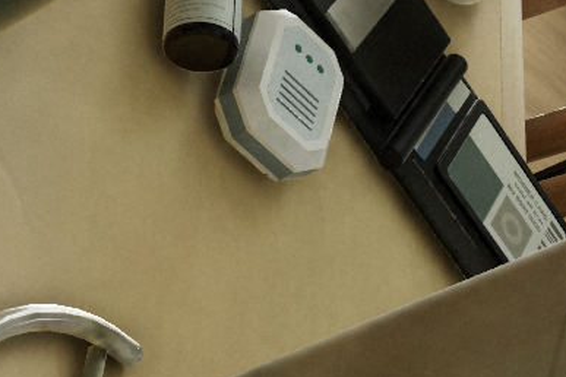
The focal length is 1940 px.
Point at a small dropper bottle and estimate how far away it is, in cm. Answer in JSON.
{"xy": [205, 34], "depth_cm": 65.2}
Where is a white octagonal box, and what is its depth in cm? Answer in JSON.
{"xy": [259, 101], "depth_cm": 66.4}
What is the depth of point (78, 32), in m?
0.638
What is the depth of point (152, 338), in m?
0.610
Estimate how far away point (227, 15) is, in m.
0.659
